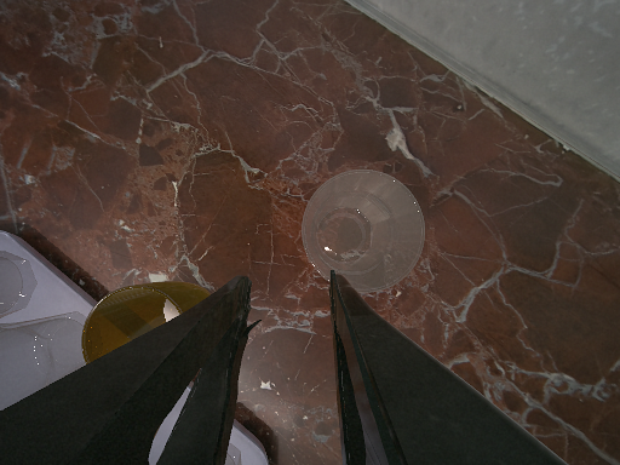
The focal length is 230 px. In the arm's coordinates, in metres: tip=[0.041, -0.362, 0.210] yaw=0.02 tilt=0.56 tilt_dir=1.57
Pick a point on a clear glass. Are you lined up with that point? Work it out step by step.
Clear glass: at (378, 244)
Going straight down, the gripper lands at: (300, 261)
Error right in the picture ≈ 0.074 m
Error up in the picture ≈ 0.019 m
Picture right, in the arm's axes = (cos(yaw), sin(yaw)) = (cos(0.02), sin(0.02)) = (1.000, 0.020)
Picture up, in the arm's axes = (-sin(yaw), cos(yaw)) = (-0.020, 1.000)
Move = error right × picture right + error up × picture up = 0.074 × (1.000, 0.020) + 0.019 × (-0.020, 1.000) = (0.074, 0.020) m
New position = tip + move = (0.041, -0.362) + (0.074, 0.020) = (0.115, -0.342) m
Length of the move = √(0.074² + 0.020²) = 0.077 m
Lined up (within 0.02 m)? 0.077 ≥ 0.02, so no
